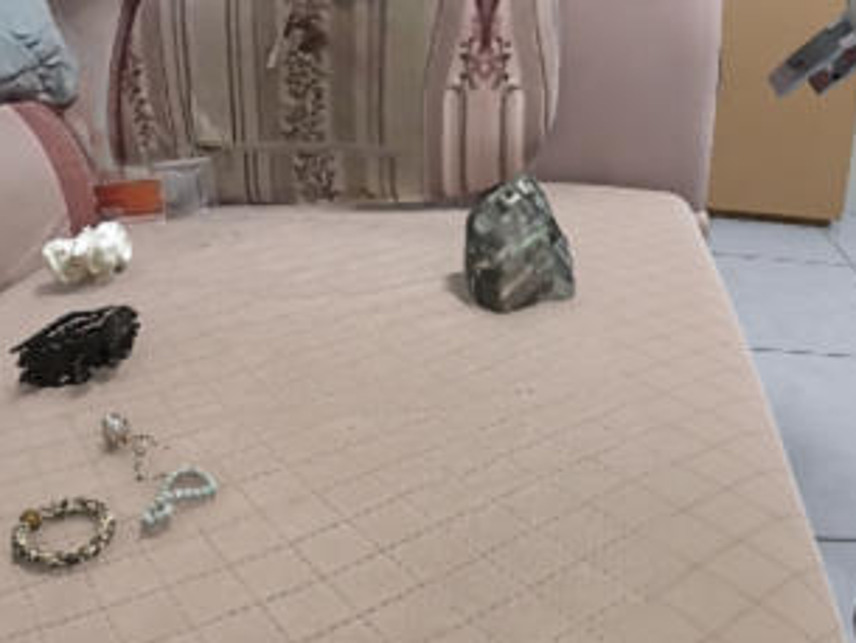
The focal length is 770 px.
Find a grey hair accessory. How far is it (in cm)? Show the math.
Position in the image: (509, 223)
Opposite edges: (463, 256), (561, 232)
Size in the image = sqrt((561 - 463)**2 + (256 - 232)**2) = 101 px
Physical size ~ 9.3 cm
Distance from the camera = focal length * physical size / size in the image = 770 * 9.3 / 101 = 70.9 cm
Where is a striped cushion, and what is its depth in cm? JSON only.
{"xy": [343, 63], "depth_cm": 86.5}
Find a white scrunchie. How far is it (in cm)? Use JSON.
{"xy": [116, 254], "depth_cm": 68.8}
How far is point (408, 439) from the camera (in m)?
0.481
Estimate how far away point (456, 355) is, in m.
0.581
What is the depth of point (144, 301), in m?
0.653
